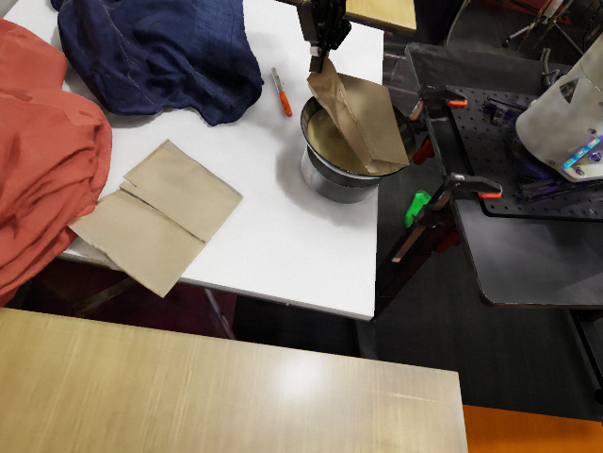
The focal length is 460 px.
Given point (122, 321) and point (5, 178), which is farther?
point (122, 321)

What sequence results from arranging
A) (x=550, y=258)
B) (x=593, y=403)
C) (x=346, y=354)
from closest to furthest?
(x=550, y=258) → (x=346, y=354) → (x=593, y=403)

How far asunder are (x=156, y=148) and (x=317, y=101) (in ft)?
0.92

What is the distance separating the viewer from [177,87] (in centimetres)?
82.9

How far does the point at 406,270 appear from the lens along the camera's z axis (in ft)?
3.67

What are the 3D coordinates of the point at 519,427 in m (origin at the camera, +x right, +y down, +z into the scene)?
(0.673, 0.621, 1.412)

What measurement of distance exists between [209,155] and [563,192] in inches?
24.42

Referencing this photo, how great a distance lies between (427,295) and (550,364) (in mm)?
469

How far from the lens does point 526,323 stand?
5.331 ft

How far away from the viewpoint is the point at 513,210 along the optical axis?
755 millimetres

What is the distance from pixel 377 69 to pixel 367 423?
756 mm

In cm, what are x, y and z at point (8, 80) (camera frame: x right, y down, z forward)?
(-47.5, -23.6, 74.1)

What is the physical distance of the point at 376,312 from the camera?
1342mm

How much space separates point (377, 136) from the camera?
2.348 feet

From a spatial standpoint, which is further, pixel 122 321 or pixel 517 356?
pixel 517 356

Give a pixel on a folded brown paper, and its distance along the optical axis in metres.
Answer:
(378, 140), 0.712 metres

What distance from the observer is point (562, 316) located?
5.495 feet

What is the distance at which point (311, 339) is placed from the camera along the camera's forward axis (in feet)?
4.67
